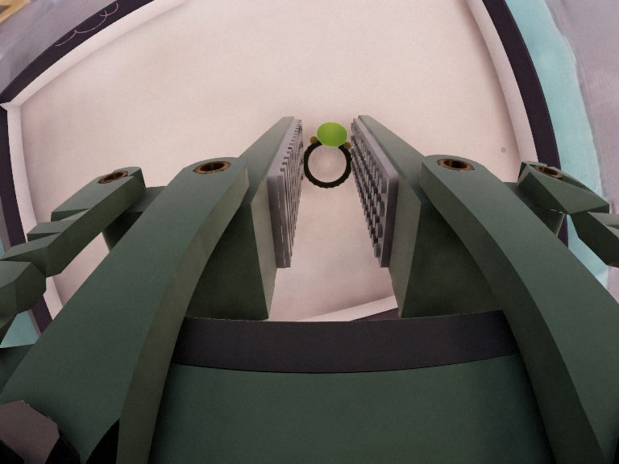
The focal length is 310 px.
Input: Depth of point (x=101, y=423) from the viewer? I need it in millimeters. Number only.
Output: 11
Input: Does point (x=330, y=184) lie beyond 90 millimetres of the camera?
Output: yes
Input: Determine whether point (x=227, y=43) is located at a distance greater than 70 millimetres from the camera.
Output: yes
Input: Please report the distance between the lens and point (x=446, y=79). I need it in millimeters. Number only.
Output: 132
Input: Can you measure point (x=330, y=184) to point (x=317, y=247)? I need it in millimeters. Number only.
Output: 37
Input: How far are point (x=446, y=79) and point (x=101, y=423) from each other? I need it in millimeters. Number only.
Output: 170
